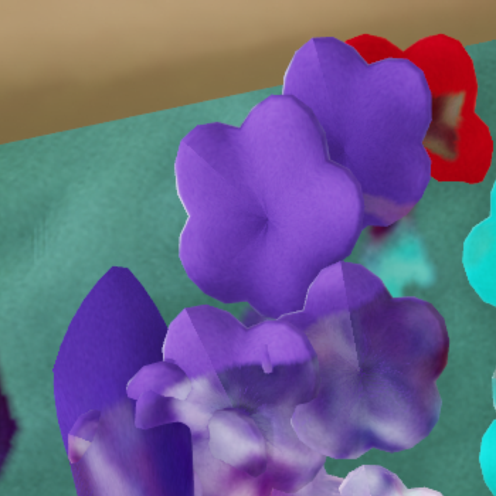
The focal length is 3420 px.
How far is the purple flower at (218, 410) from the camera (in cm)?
64.1
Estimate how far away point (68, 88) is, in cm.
70.5
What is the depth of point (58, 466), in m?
0.680
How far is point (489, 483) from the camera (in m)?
0.662
